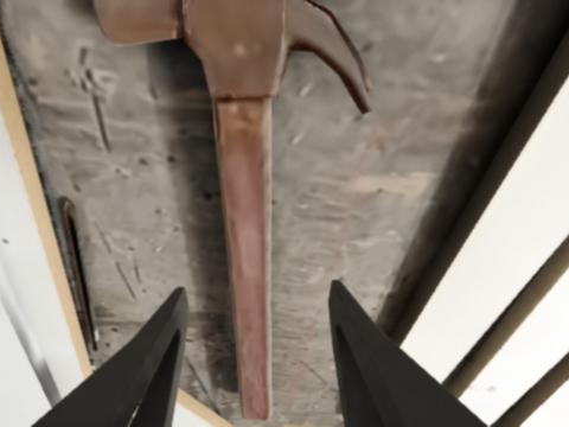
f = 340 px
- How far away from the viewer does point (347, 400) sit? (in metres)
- The depth is 0.11 m.
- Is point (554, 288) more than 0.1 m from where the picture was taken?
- yep
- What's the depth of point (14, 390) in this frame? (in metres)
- Roughly 0.29 m from the viewpoint.
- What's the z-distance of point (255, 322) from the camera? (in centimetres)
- About 25 cm.
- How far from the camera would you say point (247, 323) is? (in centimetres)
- Close to 25 cm.
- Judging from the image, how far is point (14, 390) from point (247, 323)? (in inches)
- Around 9 in.
